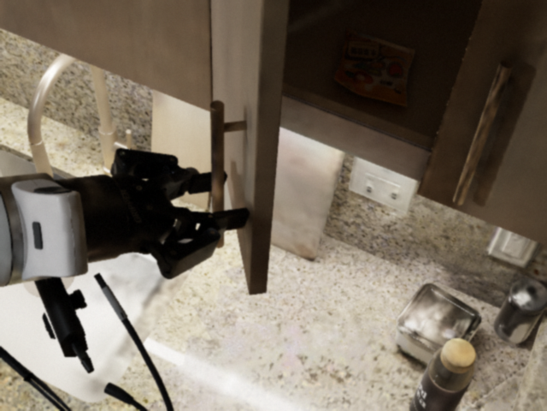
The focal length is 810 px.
Of the candy packet at x=379, y=65 and the food container at x=433, y=314, the more distant from the viewpoint is the food container.
From the camera's viewpoint, the closer of the spot at x=361, y=314 and the cabinet door at x=238, y=111 is the cabinet door at x=238, y=111.
The distance from the camera to the spot at x=54, y=236 comes out to 23.7 inches.
